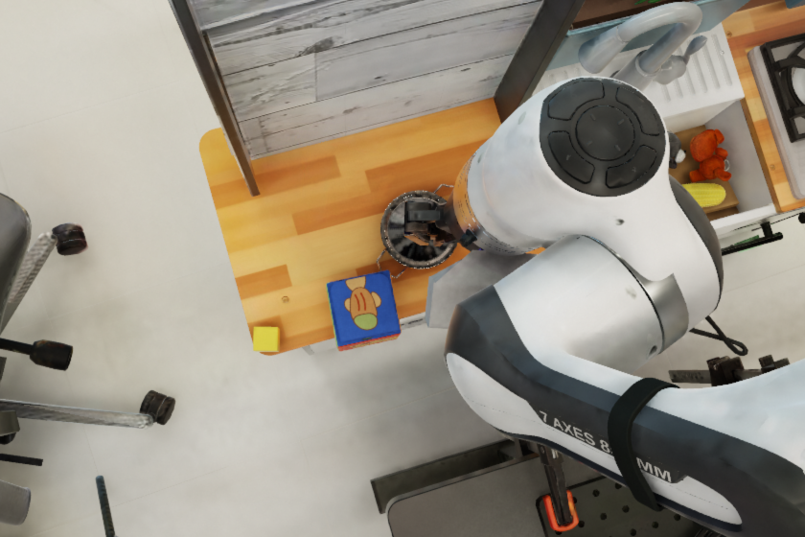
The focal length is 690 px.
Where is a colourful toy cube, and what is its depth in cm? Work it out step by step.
Pixel: (360, 310)
Edge pixels: (331, 317), (396, 303)
Apparent size = √((396 - 331)² + (317 - 303)²) = 66 px
Real size ≈ 7.7 cm
Distance from the camera = focal length · real size / apparent size = 690 · 7.7 / 66 = 80.5 cm
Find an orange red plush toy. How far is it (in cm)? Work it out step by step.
Pixel: (699, 148)
Edge pixels: (707, 129), (710, 180)
Apparent size = √((710 - 707)² + (180 - 129)²) = 51 px
Real size ≈ 7.2 cm
Distance from the camera = focal length · real size / apparent size = 690 · 7.2 / 51 = 97.4 cm
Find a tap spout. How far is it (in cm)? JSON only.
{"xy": [605, 46], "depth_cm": 75.5}
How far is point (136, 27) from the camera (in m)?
1.472
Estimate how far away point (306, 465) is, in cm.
142.1
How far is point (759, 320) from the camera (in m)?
1.519
